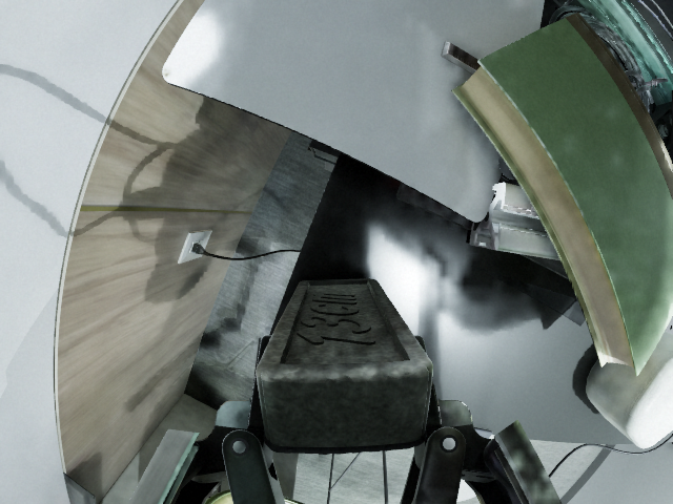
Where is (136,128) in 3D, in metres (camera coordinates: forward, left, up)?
(0.326, 0.269, 0.166)

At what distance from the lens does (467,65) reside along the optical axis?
145mm

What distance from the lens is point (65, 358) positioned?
33.0 cm

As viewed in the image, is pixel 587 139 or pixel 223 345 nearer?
pixel 587 139

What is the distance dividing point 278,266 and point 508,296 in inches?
41.42

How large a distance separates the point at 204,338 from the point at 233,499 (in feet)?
4.36

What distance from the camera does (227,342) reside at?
123.0 centimetres

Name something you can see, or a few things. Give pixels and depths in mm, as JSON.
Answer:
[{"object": "dark grey block", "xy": [347, 399], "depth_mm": 74}, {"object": "green book", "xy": [593, 218], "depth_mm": 117}]

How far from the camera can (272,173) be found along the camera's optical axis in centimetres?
115.4

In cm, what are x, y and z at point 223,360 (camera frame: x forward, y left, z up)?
(124.0, 50.3, -48.4)

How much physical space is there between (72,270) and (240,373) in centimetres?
107.7

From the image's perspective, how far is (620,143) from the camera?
120mm

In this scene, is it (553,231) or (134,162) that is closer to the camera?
(553,231)

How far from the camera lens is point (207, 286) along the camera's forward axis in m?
1.01

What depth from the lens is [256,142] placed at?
0.82 meters

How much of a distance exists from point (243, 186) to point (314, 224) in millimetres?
785

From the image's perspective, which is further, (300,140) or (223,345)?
(223,345)

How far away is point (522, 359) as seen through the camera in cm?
21.5
